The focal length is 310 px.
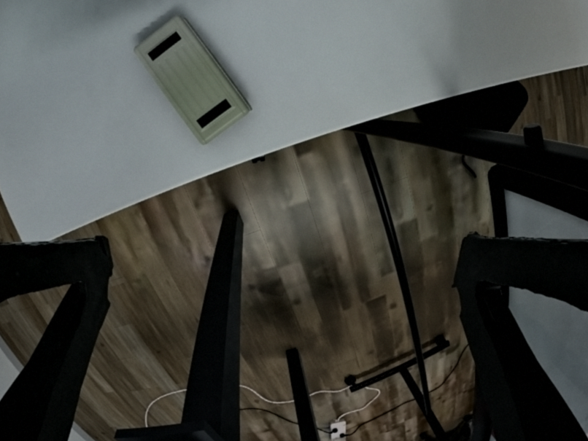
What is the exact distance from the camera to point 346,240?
1202 mm

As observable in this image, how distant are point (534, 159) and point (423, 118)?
0.922 meters

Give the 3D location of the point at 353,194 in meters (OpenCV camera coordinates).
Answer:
(0.220, -0.096, 1.144)

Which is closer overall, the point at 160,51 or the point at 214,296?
the point at 160,51

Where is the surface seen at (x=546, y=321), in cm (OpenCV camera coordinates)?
(27.8, 11.4, 25.5)

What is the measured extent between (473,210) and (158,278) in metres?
1.374

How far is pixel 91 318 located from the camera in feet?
0.201

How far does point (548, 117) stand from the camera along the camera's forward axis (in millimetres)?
1161

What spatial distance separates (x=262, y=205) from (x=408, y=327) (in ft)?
3.088

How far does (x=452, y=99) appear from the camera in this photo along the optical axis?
2.907ft

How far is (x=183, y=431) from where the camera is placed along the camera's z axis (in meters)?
0.222

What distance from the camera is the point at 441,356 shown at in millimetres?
1544

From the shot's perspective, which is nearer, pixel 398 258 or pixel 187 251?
pixel 398 258

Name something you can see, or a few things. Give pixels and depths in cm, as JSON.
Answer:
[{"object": "whiteboard eraser", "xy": [184, 87], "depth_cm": 23.0}]

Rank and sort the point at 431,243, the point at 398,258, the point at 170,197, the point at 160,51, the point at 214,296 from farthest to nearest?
the point at 431,243 > the point at 170,197 > the point at 398,258 > the point at 214,296 > the point at 160,51

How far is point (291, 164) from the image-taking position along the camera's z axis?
1075mm

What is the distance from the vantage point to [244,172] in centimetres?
106.2

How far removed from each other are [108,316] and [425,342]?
156.0 cm
